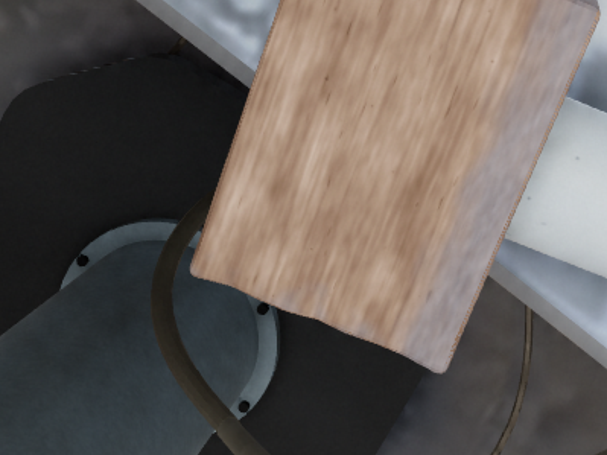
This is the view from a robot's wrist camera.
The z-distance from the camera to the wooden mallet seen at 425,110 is 27 cm.
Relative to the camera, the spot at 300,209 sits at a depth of 28 cm.
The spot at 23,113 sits 114 cm from the camera.
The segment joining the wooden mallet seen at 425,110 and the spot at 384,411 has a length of 89 cm.
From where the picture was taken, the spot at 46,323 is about 92 cm away.
